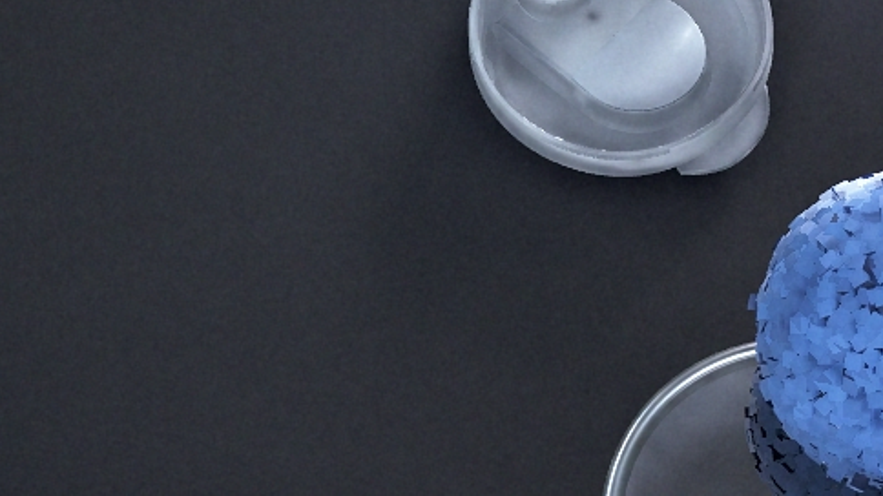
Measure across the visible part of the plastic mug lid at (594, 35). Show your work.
Actual size: about 8.5 cm
Edges: (469, 35), (773, 35)
Size in pixels = 773 - 469 = 304 px
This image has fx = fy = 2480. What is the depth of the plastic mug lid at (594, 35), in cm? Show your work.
Distance from the camera = focal length * actual size / size in pixels = 2480 * 8.5 / 304 = 69.3 cm
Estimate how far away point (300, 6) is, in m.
0.73
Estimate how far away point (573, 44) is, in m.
0.70
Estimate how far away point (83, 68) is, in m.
0.72
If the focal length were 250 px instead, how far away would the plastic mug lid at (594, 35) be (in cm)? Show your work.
Distance from the camera = focal length * actual size / size in pixels = 250 * 8.5 / 304 = 7.0 cm
